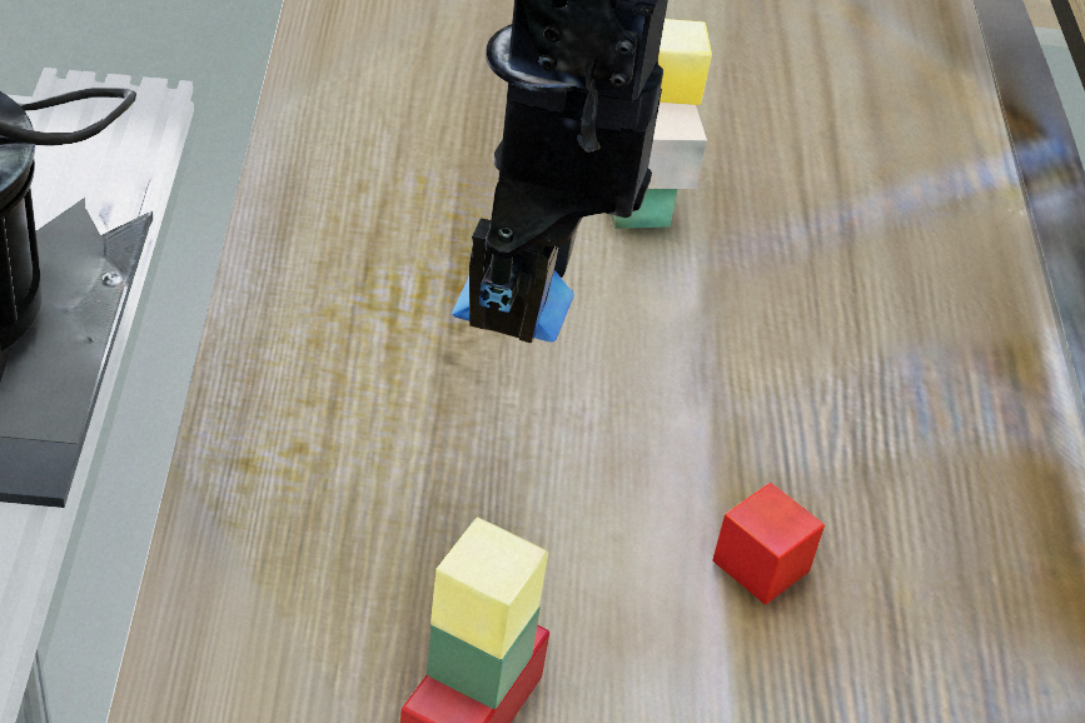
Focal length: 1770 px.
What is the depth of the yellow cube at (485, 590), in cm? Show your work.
Physical size ≈ 4.1 cm
Edge pixels: (461, 639), (514, 534)
Size in pixels = √((514 - 461)² + (639 - 534)²) = 118 px
Distance from the camera = focal length · physical size / size in pixels = 1770 · 4.1 / 118 = 61.5 cm
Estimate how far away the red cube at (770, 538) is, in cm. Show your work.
Physical size ≈ 4.1 cm
Edge pixels: (735, 580), (799, 504)
Size in pixels = √((799 - 735)² + (580 - 504)²) = 99 px
Distance from the camera = focal length · physical size / size in pixels = 1770 · 4.1 / 99 = 73.3 cm
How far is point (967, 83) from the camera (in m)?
1.006
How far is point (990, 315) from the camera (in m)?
0.862
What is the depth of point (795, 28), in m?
1.029
